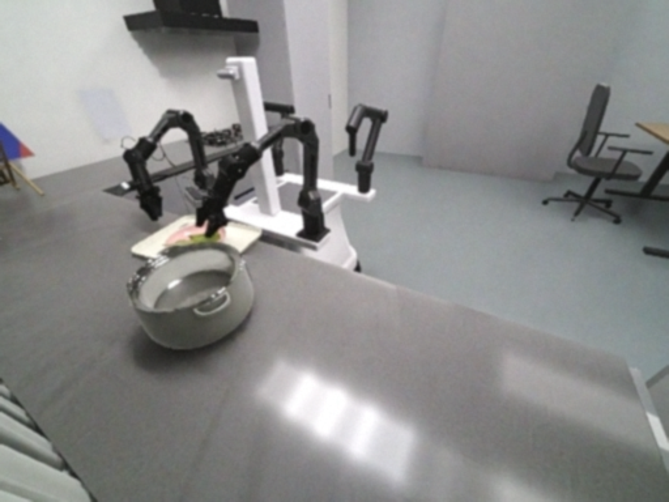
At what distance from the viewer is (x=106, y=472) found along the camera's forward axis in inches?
16.56

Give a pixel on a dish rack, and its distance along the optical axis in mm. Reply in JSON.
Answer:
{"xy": [5, 178], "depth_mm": 1389}

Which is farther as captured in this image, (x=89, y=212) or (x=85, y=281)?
(x=89, y=212)

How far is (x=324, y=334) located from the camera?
62.0 centimetres

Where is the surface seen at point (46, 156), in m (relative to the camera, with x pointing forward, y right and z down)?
(1.585, -1.730, -0.569)

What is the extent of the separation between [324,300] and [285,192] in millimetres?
926

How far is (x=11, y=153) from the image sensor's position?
1.338 meters

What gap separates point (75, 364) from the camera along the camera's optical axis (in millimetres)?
576

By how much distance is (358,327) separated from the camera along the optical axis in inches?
24.87

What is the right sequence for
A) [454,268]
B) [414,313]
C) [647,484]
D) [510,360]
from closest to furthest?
[647,484] → [510,360] → [414,313] → [454,268]

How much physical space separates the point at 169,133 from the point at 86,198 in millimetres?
1100

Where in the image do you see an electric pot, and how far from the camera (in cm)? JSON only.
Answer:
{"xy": [165, 290], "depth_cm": 66.8}

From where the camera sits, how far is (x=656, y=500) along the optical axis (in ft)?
1.233

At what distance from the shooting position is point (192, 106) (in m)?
2.260

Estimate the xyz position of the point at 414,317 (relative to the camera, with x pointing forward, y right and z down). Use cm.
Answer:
(65.2, 19.8, 16.3)

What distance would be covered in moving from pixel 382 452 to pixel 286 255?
59.1 centimetres

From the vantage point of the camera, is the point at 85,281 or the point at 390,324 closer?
the point at 390,324

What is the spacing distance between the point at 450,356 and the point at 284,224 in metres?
0.863

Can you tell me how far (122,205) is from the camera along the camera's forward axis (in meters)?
1.221
